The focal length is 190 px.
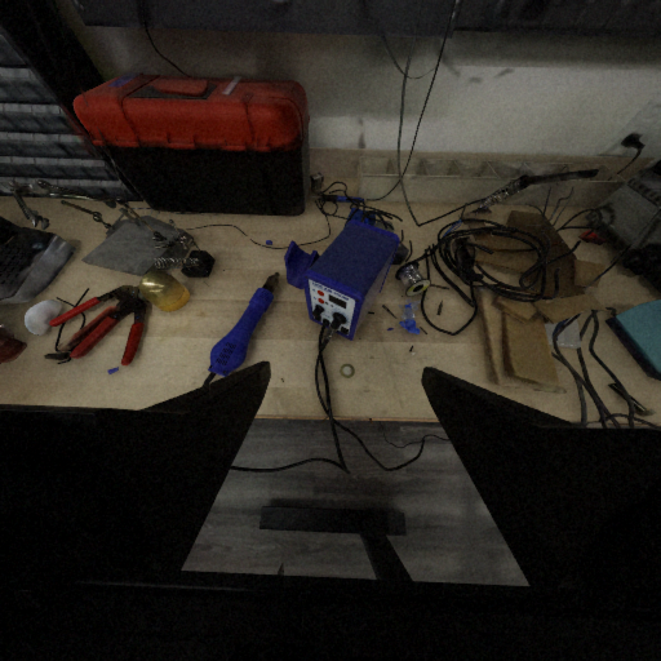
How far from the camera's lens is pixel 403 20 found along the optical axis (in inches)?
13.17

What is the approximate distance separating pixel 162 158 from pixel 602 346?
1.03 metres

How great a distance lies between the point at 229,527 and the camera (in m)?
0.93

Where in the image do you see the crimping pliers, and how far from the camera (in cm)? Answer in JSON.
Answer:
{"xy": [65, 345], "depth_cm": 34.4}

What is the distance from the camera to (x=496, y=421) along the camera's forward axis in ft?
0.21

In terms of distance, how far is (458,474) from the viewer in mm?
1044

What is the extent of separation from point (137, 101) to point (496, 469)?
29.07 inches

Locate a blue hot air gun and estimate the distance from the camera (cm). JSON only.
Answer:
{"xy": [238, 340], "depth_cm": 33.6}

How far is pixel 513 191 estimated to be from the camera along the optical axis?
43.6 cm

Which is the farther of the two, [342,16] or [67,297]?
[67,297]

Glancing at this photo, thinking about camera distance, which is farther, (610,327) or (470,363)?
(610,327)

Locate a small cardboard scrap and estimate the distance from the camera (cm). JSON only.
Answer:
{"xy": [513, 307], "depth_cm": 37.9}

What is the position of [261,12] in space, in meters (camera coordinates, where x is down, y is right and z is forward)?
(-0.550, -0.119, 0.330)

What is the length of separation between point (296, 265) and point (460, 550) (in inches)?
57.47

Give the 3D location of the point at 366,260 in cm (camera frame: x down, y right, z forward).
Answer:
(-10.5, 5.3, 28.6)

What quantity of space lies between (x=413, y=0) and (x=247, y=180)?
420 millimetres

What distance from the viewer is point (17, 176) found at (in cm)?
53.0

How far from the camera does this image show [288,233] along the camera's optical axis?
526 millimetres

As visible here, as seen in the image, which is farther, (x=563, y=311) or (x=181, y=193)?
(x=181, y=193)

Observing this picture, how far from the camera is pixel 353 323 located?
31.5 cm

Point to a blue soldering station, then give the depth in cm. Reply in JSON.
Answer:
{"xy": [359, 244], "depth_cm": 30.2}
